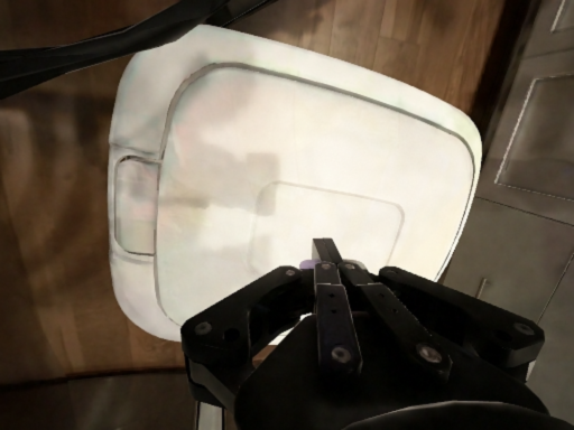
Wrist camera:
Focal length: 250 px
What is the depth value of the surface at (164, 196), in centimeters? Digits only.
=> 21.0
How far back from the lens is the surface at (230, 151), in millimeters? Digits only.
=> 203
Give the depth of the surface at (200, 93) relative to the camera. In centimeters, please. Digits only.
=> 19.1
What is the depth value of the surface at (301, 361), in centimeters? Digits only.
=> 7.6
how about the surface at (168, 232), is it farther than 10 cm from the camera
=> Yep.
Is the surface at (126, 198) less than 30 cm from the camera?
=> Yep.
